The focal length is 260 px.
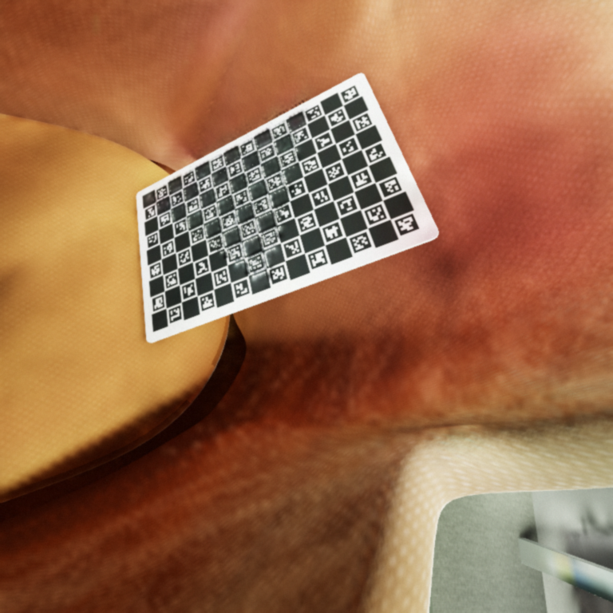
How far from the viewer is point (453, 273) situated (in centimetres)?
21.5

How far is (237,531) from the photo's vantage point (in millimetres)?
147

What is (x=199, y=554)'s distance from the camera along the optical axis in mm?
143

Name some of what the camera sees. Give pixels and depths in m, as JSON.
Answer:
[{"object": "chequered board", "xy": [262, 203], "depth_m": 0.271}]

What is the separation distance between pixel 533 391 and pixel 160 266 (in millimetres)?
337

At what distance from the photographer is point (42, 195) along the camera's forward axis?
28.6 centimetres

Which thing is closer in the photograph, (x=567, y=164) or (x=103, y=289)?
(x=567, y=164)

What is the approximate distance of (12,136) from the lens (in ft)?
0.961

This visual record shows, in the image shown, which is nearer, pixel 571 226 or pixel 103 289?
pixel 571 226

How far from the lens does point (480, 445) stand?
0.133 meters

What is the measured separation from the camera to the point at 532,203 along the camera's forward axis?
0.192 m

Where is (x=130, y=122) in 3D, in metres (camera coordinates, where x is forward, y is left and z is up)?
(0.360, 0.241, 0.252)

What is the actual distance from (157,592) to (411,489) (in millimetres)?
136

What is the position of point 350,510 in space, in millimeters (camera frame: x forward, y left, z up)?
(127, -21, -98)

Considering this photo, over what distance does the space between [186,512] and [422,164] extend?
0.333 metres

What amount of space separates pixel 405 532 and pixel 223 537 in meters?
0.101

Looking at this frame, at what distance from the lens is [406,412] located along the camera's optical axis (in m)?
0.176

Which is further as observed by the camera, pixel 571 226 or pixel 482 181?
pixel 482 181
